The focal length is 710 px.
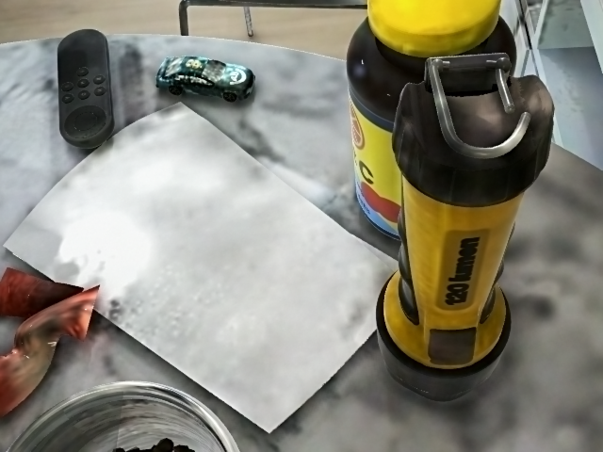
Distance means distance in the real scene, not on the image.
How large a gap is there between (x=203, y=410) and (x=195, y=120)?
276 mm

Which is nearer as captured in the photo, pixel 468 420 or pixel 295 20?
pixel 468 420

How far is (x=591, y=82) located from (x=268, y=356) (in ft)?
2.318

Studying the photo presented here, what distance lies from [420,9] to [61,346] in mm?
276

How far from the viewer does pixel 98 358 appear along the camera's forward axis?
41.1 centimetres

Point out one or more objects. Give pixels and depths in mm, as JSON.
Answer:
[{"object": "black remote control", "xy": [92, 129], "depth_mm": 482}, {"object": "toy car", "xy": [183, 75], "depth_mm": 500}, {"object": "crumpled wrapper", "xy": [19, 373], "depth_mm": 400}, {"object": "white paper", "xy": [199, 283], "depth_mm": 423}]

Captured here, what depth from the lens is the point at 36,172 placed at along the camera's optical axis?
1.606 feet

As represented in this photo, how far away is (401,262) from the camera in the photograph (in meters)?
0.307

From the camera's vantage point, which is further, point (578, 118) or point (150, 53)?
point (578, 118)

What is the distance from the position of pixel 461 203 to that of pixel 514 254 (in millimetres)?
207

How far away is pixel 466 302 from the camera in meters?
0.301

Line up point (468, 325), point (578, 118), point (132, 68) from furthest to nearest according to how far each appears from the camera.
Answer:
point (578, 118)
point (132, 68)
point (468, 325)

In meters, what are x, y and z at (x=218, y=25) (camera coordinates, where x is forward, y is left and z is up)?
(1.640, 0.193, 0.463)

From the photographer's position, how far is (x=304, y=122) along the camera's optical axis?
48.8 cm

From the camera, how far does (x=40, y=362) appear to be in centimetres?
40.7

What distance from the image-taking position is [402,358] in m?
0.346

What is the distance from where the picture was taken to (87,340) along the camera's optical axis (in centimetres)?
41.8

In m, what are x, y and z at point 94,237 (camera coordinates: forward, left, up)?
(0.450, 0.131, -0.007)
